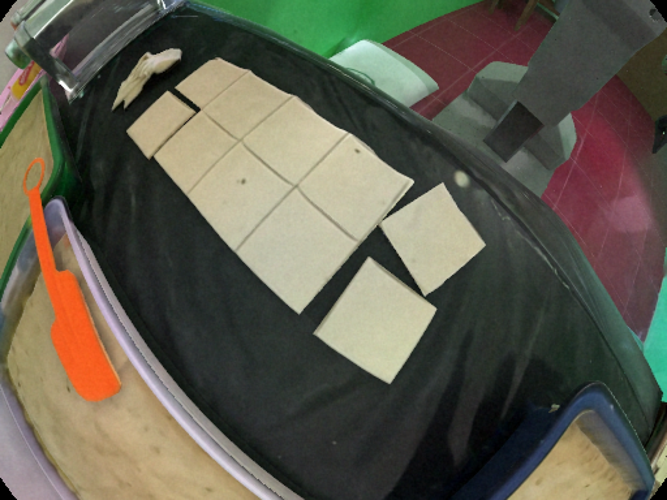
Depth of the cream dough sheet at (379,320) from the viewer (millimetres)? Answer in JSON. Answer: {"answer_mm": 148}
depth from camera for the silver pasta machine at (82,82)
Give it in millimetres. Answer in JSON. Answer: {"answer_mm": 199}
The orange spatula at (94,386): more than 80 millimeters from the lens or not? Answer in JSON. Answer: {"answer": true}
